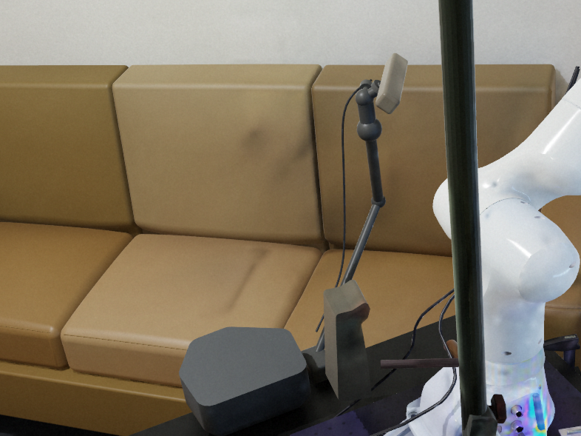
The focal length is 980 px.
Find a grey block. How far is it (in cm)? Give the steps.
Position in the image: (214, 382)
Edges: (184, 396), (301, 352)
Size in the image = √((301 - 184)² + (396 - 352)²) = 125 px
Real size ≈ 21.5 cm
Depth = focal length · real size / size in the image = 980 · 21.5 / 125 = 168.6 cm
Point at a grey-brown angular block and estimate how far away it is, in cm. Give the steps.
Position in the image: (347, 314)
Edges: (346, 282), (349, 400)
Size in the image = √((349 - 346)² + (400 - 282)²) = 118 px
Real size ≈ 18.6 cm
Depth = focal length · real size / size in the image = 980 · 18.6 / 118 = 154.5 cm
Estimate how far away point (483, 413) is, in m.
1.100
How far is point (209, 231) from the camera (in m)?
2.812
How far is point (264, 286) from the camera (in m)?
2.542
